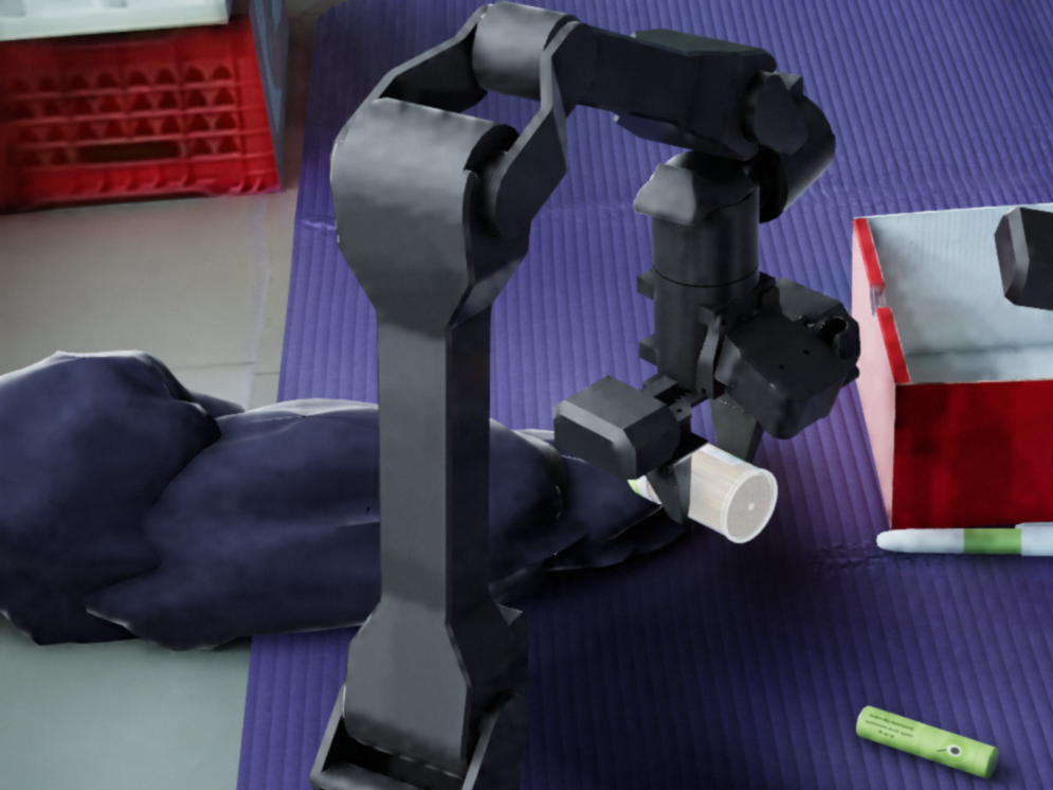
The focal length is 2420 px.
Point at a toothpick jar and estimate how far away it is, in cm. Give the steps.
Location: (739, 517)
Opposite edges: (712, 528), (743, 460)
Apparent span = √((743 - 712)² + (528 - 460)²) = 75 px
Actual span ≈ 4.2 cm
Depth = focal length · actual span / apparent span = 2420 · 4.2 / 75 = 135.5 cm
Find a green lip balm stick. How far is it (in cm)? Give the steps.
Location: (897, 729)
Opposite edges: (858, 718), (995, 764)
Apparent span = √((995 - 858)² + (764 - 718)²) = 145 px
Actual span ≈ 7.7 cm
Depth = focal length · actual span / apparent span = 2420 · 7.7 / 145 = 128.5 cm
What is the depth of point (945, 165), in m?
1.839
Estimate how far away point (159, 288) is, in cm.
174.3
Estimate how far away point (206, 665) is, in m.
1.386
